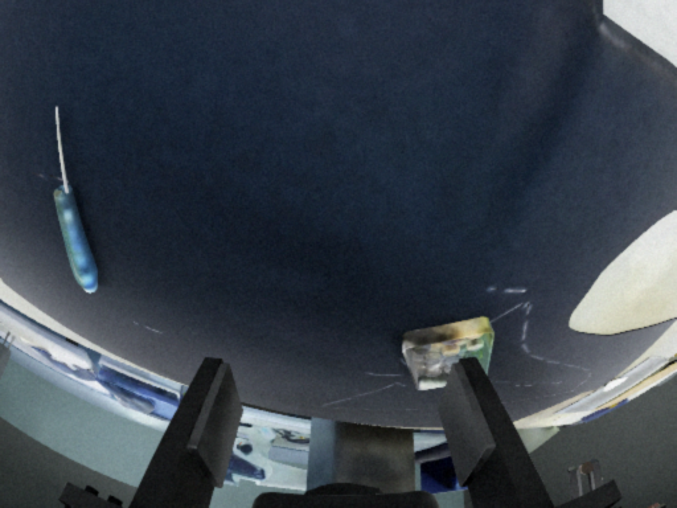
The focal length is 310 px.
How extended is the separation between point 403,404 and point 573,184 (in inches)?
11.04

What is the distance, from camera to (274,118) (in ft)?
0.336

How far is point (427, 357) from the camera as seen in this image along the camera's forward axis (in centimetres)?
20.9

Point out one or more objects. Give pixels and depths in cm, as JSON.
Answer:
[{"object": "grey blue cloth", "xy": [127, 402], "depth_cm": 94.1}, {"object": "studded rectangular block", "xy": [433, 363], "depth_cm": 21.5}]

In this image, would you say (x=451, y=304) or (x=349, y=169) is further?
(x=451, y=304)

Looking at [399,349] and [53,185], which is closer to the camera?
[53,185]

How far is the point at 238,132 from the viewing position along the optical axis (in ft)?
0.349

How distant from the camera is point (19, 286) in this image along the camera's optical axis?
0.203 meters

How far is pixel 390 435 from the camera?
0.439 m

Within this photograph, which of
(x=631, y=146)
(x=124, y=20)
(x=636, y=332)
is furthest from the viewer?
(x=636, y=332)

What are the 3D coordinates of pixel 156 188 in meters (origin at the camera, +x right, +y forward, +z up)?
(-0.084, 0.124, 0.030)

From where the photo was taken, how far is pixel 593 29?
61 mm

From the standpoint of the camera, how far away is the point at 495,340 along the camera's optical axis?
0.207 m

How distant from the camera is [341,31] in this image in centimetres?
8.0

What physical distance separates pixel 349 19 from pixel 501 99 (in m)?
0.059

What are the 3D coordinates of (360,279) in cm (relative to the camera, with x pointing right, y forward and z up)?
(1.1, 16.2, -1.4)

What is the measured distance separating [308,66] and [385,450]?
1.648ft

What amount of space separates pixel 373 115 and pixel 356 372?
20.7 cm
